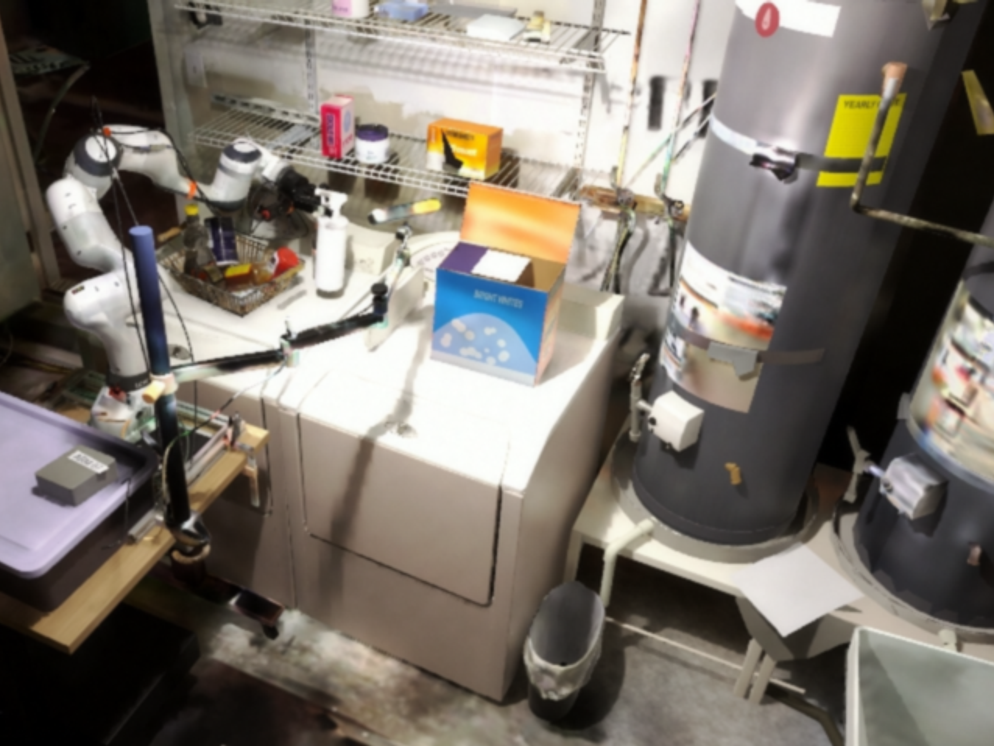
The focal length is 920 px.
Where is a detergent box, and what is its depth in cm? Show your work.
Position in the image: (494, 326)
Opposite edges: (481, 373), (520, 190)
Apparent size = √((520 − 481)² + (373 − 190)²) = 187 px
Real size ≈ 45.9 cm
Distance = focal length × real size / apparent size = 920 × 45.9 / 187 = 225.8 cm
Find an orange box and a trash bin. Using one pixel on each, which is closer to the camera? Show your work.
Orange box: pixel (485, 144), depth ≈ 241.8 cm
Trash bin: pixel (567, 650), depth ≈ 268.9 cm
Depths: 241.8 < 268.9
Closer to the camera: orange box
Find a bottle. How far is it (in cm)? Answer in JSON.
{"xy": [200, 235], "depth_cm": 248.6}
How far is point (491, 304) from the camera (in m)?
2.181
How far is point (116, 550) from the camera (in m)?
1.972
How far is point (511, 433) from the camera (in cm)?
215.3
